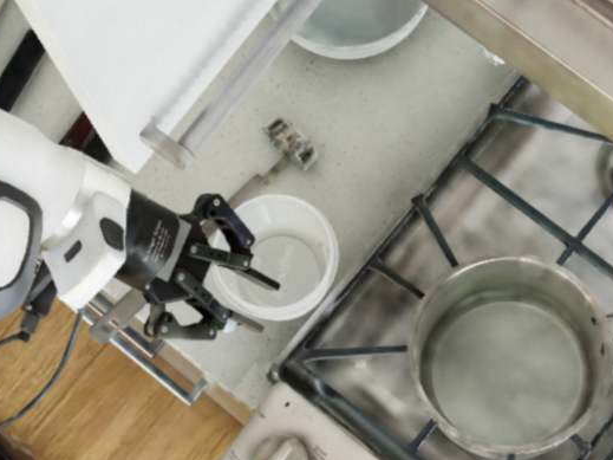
Which is closer to the camera if you compare the open cupboard door at 123,32 and point 50,363? -> The open cupboard door at 123,32.
From the camera, how far is the steel saucepan at 469,352? -> 1.48 m.
Point 255,140 is further than point 256,64 by how much? -> 0.56 m.
Is distance camera to point 13,207 smaller than 0.74 m? -> No.
Give an estimate of the distance between point 163,329 and the steel saucepan at 469,352. -> 0.29 m.
Give the depth of point 109,196 relative to the camera. -> 1.33 m.
Depth reading at point 212,1? -> 1.00 m.
